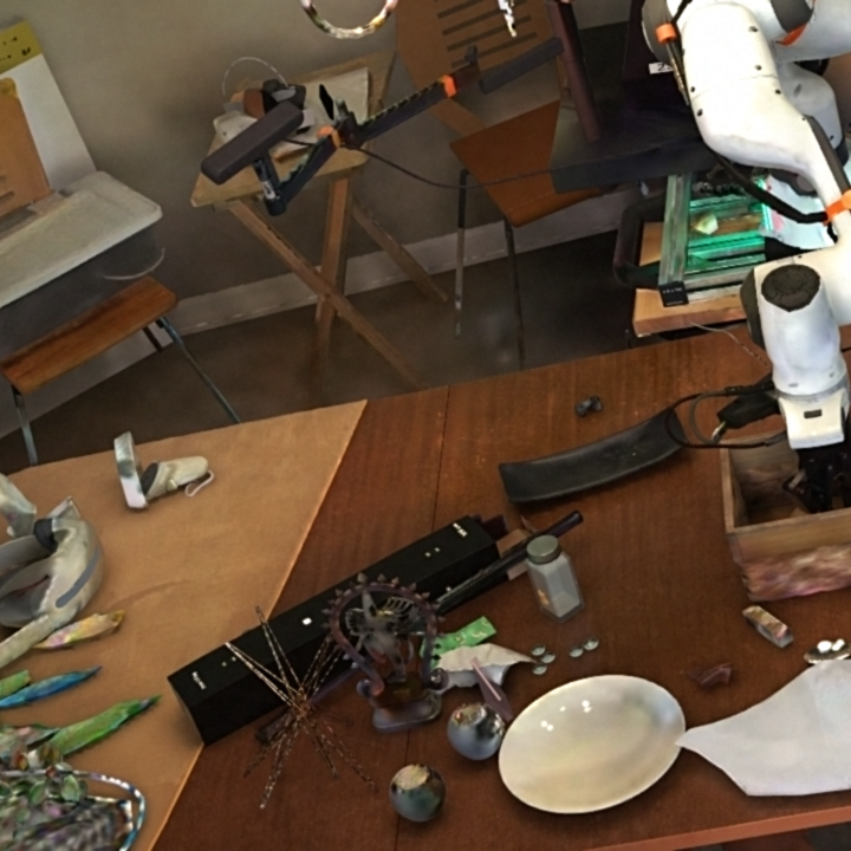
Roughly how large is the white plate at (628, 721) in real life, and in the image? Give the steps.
Physical size: about 21.9 cm
Opposite edges: (501, 774), (683, 713)
Size in the image = sqrt((683 - 501)^2 + (774 - 713)^2) = 192 px
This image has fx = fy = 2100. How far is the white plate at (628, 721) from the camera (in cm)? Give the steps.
Depth = focal length * physical size / size in the image = 2100 * 21.9 / 192 = 239.5 cm
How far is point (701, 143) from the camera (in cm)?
332.6
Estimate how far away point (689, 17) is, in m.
2.536
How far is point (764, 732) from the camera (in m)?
2.390
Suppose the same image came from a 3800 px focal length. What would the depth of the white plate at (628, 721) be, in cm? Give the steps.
Depth = focal length * physical size / size in the image = 3800 * 21.9 / 192 = 433.4 cm
